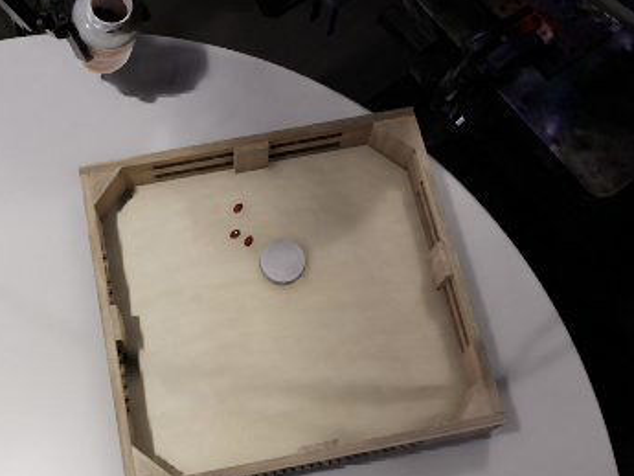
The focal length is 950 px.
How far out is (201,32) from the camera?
211.0 cm

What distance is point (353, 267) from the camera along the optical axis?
846mm

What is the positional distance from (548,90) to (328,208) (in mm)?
270

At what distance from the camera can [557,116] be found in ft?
3.140

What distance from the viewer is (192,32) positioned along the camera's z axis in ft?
6.914

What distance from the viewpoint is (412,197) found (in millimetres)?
872

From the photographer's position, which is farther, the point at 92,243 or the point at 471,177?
the point at 471,177

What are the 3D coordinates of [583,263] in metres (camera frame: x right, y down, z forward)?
(0.481, 0.045, 1.796)

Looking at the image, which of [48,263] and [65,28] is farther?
[48,263]

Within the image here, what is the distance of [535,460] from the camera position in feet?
2.651

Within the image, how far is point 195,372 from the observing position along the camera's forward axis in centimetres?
80.3

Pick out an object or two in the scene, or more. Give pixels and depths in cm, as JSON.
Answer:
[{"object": "wooden tray", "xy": [169, 263], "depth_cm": 83.2}, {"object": "white bottle", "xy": [109, 13], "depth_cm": 78.6}, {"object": "white cap", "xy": [289, 261], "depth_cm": 83.2}]

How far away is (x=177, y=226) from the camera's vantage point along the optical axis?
0.844m

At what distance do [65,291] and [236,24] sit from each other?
1.412 meters

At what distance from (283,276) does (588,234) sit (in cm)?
110.6

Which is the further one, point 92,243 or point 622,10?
point 92,243

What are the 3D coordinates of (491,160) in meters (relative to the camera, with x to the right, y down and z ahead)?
(0.329, -0.148, 1.843)

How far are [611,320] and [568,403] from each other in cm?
122.3
